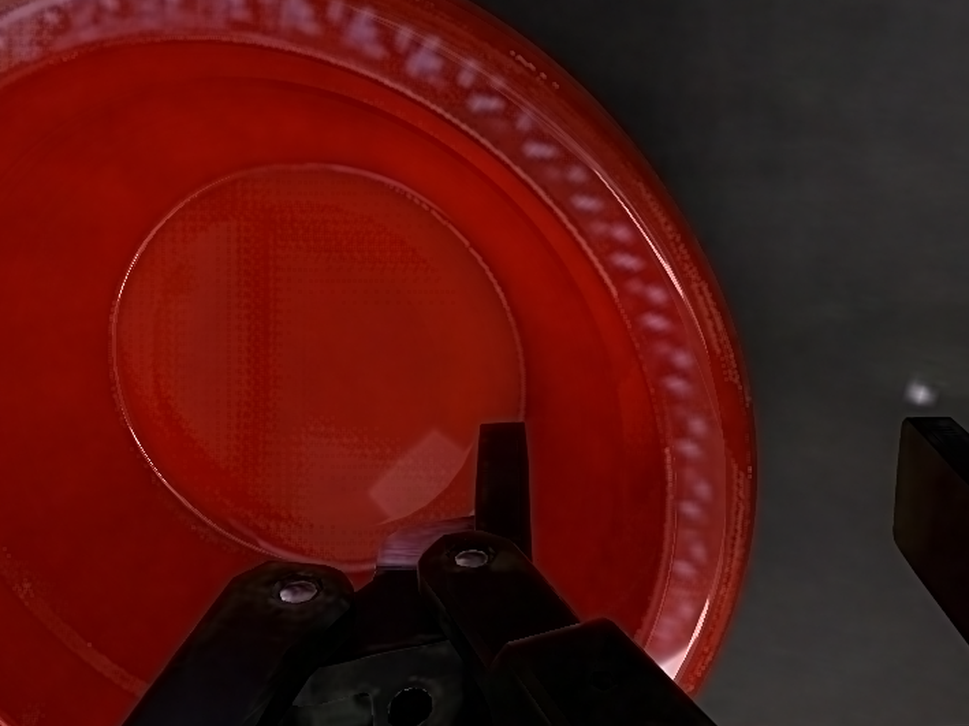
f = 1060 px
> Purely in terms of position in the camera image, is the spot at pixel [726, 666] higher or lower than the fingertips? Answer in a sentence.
The spot at pixel [726, 666] is lower in the camera image.
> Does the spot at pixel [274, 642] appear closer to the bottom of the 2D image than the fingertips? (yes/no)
Yes.
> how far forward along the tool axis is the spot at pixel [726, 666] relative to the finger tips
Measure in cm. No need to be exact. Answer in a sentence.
The forward distance from the fingertips along the tool axis to the spot at pixel [726, 666] is 6 cm.
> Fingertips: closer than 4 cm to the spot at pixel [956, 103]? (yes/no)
No
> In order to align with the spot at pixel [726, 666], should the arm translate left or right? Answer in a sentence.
Relative to the gripper, the spot at pixel [726, 666] is on the right.
